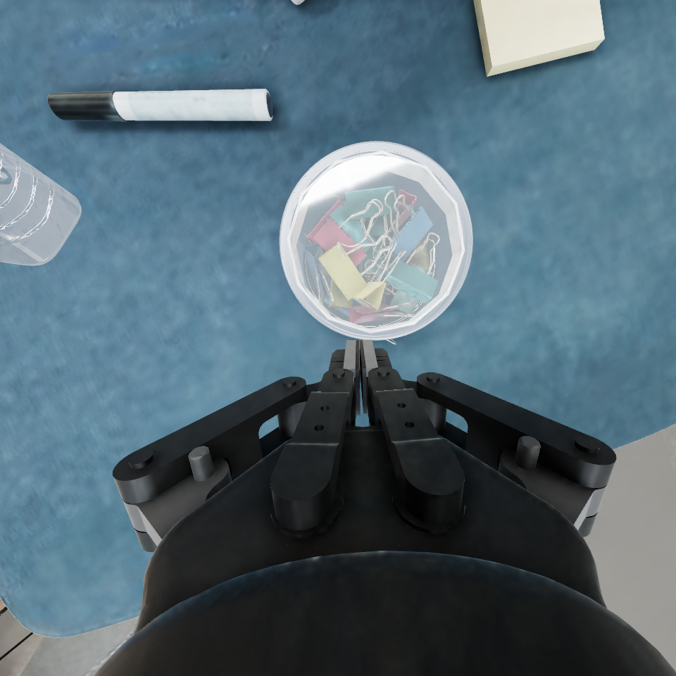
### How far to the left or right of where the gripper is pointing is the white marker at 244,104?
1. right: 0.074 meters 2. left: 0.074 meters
2. left: 0.074 meters

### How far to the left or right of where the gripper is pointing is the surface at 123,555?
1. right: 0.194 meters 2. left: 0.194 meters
2. left: 0.194 meters

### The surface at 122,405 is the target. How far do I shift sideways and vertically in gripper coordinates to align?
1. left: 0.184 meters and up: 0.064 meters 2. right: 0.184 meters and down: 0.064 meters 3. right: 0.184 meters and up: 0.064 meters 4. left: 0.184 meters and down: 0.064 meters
4. left: 0.184 meters and down: 0.064 meters

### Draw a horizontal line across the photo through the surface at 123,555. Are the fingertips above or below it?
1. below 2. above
2. above

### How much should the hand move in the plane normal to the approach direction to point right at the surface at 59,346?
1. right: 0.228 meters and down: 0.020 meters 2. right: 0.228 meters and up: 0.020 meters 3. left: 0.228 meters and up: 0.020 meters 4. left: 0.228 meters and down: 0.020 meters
4. left: 0.228 meters and down: 0.020 meters

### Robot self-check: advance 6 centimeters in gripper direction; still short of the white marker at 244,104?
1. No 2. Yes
2. Yes

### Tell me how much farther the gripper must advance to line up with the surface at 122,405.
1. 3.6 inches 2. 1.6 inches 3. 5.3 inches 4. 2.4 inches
4. 2.4 inches

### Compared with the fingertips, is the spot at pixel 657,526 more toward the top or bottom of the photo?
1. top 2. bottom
2. bottom

